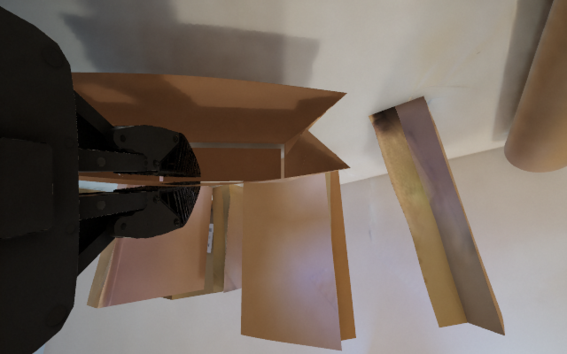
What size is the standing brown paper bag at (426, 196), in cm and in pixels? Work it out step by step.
True size: about 27.5 cm
Endpoints: (395, 106), (471, 323)
Size in the image = sqrt((471 - 395)^2 + (323 - 106)^2) = 230 px
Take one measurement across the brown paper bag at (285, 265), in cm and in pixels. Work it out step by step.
True size: about 21.5 cm
Endpoints: (241, 270), (347, 260)
Size in the image = sqrt((347 - 241)^2 + (270 - 260)^2) = 106 px
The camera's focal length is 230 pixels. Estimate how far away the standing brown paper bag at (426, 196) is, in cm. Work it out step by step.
Depth = focal length * true size / size in the image = 230 * 27.5 / 230 = 27.5 cm
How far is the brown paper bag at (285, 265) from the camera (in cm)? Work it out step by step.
Depth = focal length * true size / size in the image = 230 * 21.5 / 106 = 46.7 cm
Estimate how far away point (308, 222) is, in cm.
41.1
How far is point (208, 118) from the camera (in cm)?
23.5
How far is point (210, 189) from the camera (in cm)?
64.5
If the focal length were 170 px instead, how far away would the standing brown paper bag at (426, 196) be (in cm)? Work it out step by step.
Depth = focal length * true size / size in the image = 170 * 27.5 / 230 = 20.3 cm
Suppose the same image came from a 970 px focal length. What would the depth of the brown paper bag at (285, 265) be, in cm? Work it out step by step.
Depth = focal length * true size / size in the image = 970 * 21.5 / 106 = 196.7 cm
